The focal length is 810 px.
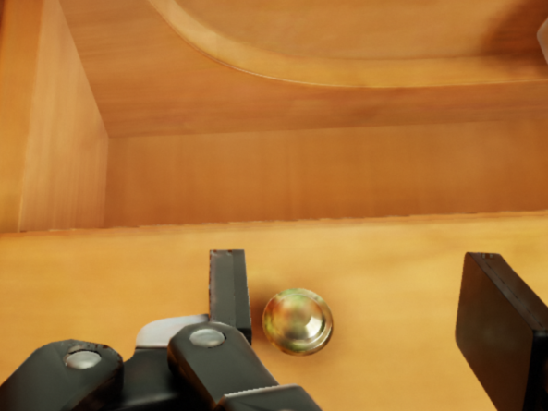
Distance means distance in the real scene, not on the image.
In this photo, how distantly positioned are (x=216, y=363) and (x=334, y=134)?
1.191 feet

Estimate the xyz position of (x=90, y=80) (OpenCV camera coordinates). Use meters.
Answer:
(-0.096, -0.065, 0.421)

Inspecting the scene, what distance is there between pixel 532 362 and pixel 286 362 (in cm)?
12.2

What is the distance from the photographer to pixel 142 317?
10.11 inches

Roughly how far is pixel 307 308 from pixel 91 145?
8.66 inches

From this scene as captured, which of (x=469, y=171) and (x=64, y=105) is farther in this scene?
(x=469, y=171)

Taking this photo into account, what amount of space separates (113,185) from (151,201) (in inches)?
0.98

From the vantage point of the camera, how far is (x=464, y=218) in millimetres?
273

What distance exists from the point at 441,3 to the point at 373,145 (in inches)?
3.67

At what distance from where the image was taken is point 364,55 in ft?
1.449

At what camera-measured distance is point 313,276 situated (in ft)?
0.862

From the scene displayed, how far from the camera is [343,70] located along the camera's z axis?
440 millimetres

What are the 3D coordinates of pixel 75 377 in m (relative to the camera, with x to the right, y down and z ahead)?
(-0.027, 0.024, 0.111)

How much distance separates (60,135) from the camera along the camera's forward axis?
358 mm

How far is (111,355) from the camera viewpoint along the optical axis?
11.7cm

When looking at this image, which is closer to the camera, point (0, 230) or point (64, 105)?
point (0, 230)

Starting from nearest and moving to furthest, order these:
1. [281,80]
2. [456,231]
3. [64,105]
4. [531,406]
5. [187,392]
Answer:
[187,392]
[531,406]
[456,231]
[64,105]
[281,80]

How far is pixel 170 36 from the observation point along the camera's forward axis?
0.392 metres

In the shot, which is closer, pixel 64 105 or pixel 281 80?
pixel 64 105

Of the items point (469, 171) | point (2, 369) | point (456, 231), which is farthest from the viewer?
point (469, 171)

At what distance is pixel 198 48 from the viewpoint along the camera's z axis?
15.87 inches

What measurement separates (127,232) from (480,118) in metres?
0.267

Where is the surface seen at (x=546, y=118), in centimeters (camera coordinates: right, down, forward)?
(15.7, -5.0, 47.4)
